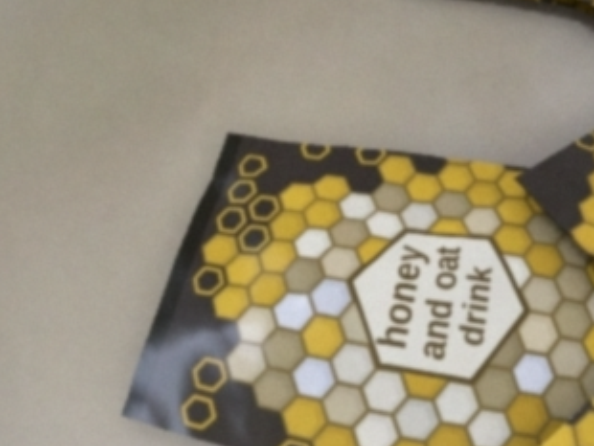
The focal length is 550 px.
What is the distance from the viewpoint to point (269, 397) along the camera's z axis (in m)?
0.104

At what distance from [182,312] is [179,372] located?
1.3cm

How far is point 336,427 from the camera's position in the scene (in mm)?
100

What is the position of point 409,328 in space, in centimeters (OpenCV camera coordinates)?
(2.2, 2.0, 10.4)

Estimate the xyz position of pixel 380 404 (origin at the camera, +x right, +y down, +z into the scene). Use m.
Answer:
(0.016, 0.034, 0.100)

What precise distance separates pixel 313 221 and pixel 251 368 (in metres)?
0.035

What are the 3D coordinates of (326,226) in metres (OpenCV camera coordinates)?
(0.006, 0.001, 0.120)

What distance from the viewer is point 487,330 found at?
0.333 feet

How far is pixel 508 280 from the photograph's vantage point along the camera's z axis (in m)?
0.105

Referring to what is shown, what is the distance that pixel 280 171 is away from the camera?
134 millimetres

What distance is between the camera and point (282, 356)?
0.350 ft

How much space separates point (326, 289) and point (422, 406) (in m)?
0.030

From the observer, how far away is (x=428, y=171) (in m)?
0.127

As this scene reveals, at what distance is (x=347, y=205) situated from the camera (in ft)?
0.408

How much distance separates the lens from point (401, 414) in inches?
3.88
